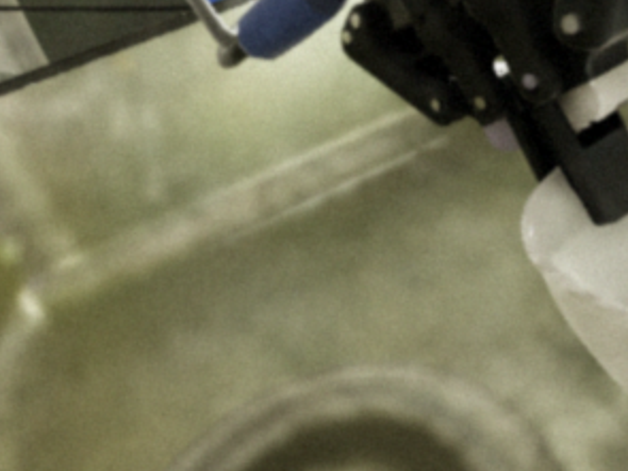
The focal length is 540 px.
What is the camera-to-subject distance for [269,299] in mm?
263

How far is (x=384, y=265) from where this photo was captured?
0.831 ft

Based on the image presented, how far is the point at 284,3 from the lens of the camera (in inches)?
3.91

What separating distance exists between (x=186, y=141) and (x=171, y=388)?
7.54 inches

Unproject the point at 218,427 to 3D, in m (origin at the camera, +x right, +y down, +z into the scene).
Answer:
(-0.034, 0.067, 0.193)

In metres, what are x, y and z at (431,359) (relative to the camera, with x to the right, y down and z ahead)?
(0.039, 0.041, 0.184)

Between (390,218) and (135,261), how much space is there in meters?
0.177

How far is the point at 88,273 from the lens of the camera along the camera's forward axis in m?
0.359

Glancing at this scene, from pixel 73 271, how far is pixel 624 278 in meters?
0.321

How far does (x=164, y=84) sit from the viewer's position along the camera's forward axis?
35.2 cm

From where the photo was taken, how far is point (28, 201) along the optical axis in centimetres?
34.1

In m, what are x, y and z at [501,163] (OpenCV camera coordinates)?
(0.107, -0.043, 0.311)

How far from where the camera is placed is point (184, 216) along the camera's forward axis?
372 millimetres

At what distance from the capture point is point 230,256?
0.328 m

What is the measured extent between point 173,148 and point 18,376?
0.170m

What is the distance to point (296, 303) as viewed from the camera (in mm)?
250
